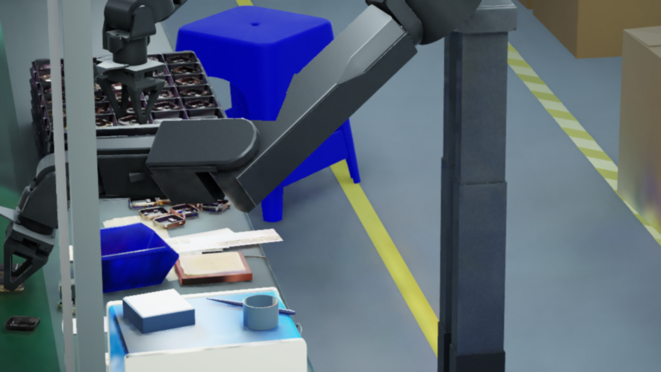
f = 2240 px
front-most of the spot at [215, 209], the white-topped blue block seen at [161, 306] = the white-topped blue block seen at [161, 306]
the white card sheet strip seen at [217, 242] distance to camera = 349 centimeters
camera range to the grey-blue cylinder seen at [262, 315] = 286 centimeters
the spot at [145, 47] depth estimate = 367 centimeters
